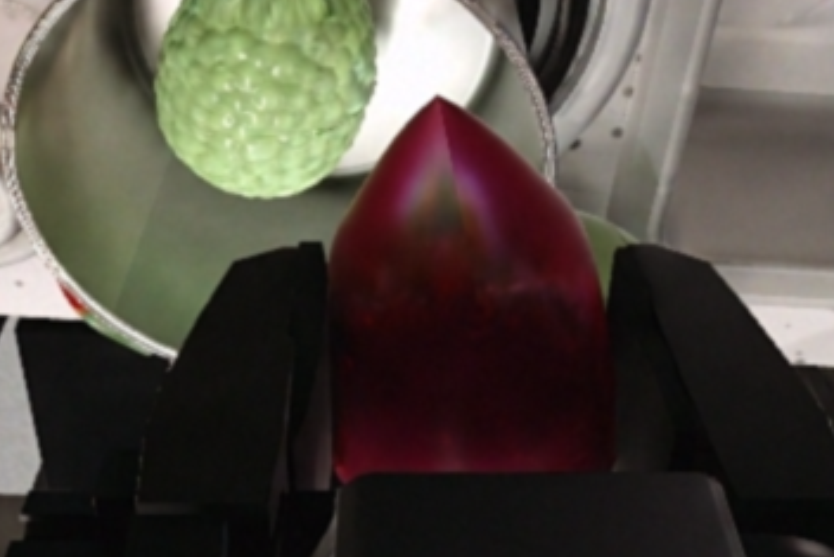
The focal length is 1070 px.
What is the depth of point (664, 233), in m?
0.29
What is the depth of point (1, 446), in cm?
111.8
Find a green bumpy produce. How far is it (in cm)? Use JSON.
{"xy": [261, 41], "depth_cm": 18.9}
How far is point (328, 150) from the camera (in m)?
0.21
